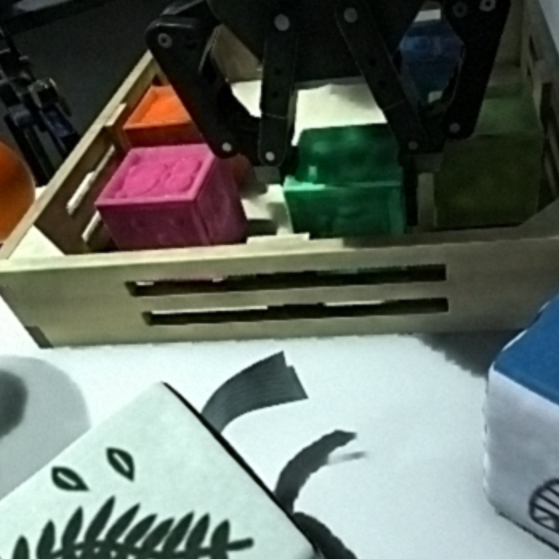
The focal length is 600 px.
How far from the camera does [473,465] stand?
221 mm

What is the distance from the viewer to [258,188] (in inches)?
15.63

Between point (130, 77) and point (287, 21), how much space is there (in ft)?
0.793

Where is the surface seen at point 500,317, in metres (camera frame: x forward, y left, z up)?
(0.262, -0.100, -0.017)

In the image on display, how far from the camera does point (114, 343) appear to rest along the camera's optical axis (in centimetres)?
31.8

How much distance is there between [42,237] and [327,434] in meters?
0.169

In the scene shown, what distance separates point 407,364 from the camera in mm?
266

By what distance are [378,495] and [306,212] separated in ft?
0.425

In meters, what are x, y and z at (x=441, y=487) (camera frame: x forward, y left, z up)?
(0.217, -0.061, -0.079)

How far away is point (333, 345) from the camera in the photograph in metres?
0.285

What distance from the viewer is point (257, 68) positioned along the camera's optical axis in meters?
0.518

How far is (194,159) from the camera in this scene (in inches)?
13.09

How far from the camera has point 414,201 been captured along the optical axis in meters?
0.274

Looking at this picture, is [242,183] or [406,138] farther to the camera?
[242,183]

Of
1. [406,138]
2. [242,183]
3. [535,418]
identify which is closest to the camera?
[535,418]

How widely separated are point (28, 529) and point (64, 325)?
0.170 metres

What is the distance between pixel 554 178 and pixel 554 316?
18.5 centimetres

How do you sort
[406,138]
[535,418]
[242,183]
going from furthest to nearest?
[242,183]
[406,138]
[535,418]

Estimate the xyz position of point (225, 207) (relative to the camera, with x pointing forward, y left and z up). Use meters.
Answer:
(0.337, 0.028, 0.038)

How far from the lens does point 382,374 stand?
10.45 inches

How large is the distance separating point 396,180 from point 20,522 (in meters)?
0.185
